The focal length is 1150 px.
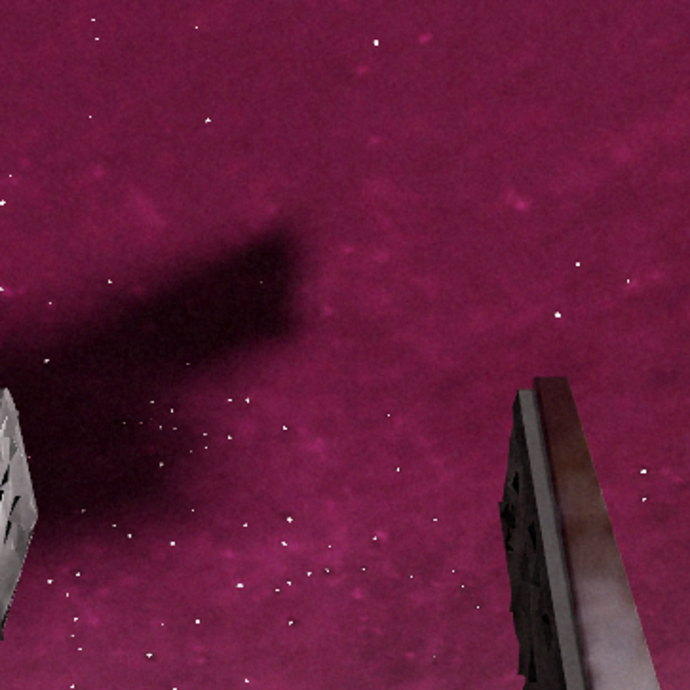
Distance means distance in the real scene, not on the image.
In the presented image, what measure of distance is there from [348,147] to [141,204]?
0.035 meters

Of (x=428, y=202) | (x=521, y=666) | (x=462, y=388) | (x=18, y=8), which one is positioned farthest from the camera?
(x=462, y=388)

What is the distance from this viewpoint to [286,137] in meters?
0.178

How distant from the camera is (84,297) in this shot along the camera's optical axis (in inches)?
7.71

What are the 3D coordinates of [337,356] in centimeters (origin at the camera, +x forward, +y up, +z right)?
(20.6, -0.2, -0.1)

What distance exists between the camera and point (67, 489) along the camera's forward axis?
8.85 inches

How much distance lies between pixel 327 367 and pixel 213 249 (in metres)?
0.032

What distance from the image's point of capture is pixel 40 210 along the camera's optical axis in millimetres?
185

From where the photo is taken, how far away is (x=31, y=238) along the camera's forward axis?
0.188 m

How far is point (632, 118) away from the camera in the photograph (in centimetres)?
17.7

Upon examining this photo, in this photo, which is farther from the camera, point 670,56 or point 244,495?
point 244,495

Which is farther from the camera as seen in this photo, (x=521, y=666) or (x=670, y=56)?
(x=670, y=56)

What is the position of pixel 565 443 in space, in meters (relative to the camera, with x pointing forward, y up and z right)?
(0.126, -0.011, 0.024)

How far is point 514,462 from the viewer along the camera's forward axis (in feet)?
0.447

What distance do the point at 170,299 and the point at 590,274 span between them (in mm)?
72

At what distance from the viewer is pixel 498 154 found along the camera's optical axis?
18.1cm

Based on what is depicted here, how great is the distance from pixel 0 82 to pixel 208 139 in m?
0.032

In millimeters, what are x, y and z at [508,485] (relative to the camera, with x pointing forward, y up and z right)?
(135, -16, 19)

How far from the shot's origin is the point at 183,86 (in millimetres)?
172

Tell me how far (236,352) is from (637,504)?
3.48 inches

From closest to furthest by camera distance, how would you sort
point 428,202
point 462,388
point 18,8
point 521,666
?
point 521,666 → point 18,8 → point 428,202 → point 462,388

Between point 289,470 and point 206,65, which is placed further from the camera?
point 289,470

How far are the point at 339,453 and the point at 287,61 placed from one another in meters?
0.082
